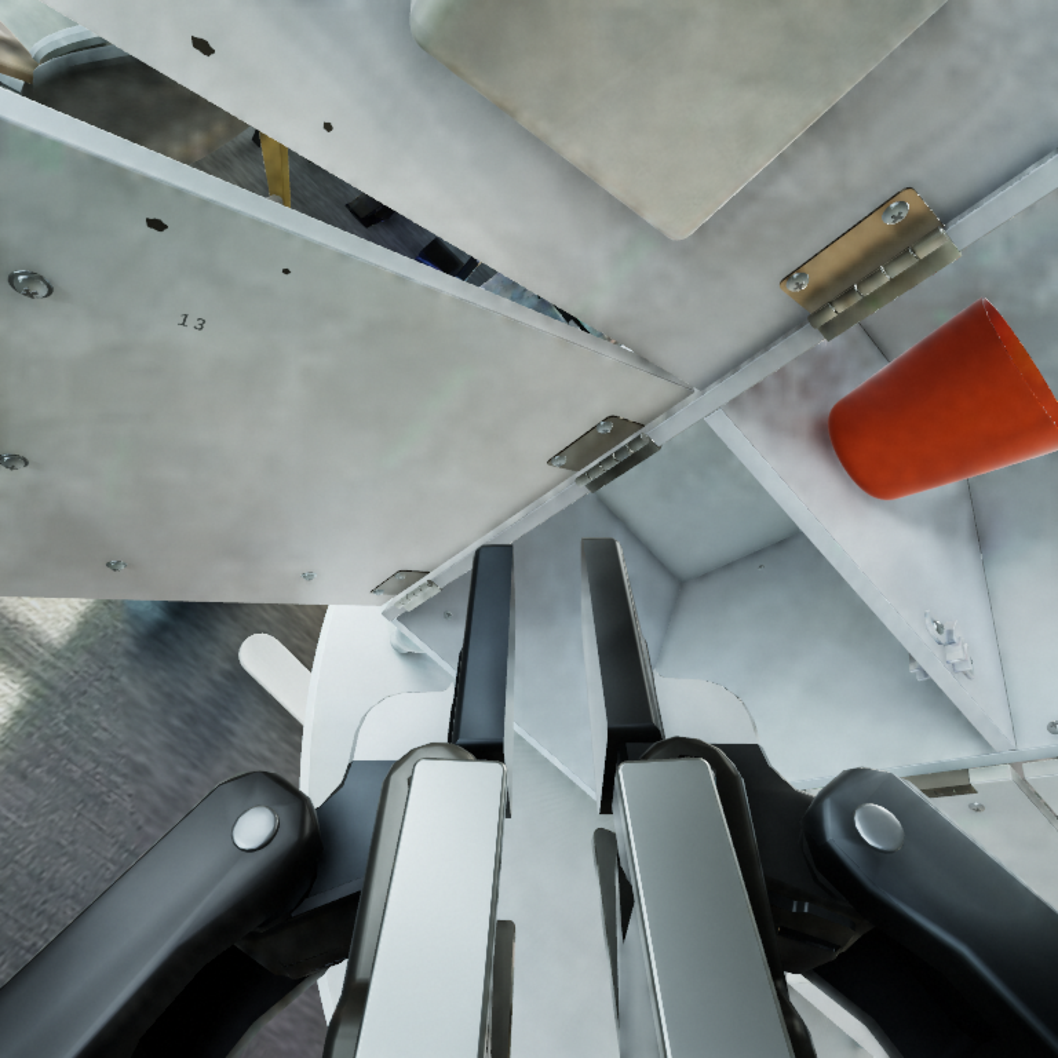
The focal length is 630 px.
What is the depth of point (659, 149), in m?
0.15
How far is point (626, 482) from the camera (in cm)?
65.0
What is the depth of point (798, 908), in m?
0.06
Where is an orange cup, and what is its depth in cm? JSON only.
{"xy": [942, 404], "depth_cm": 28.0}
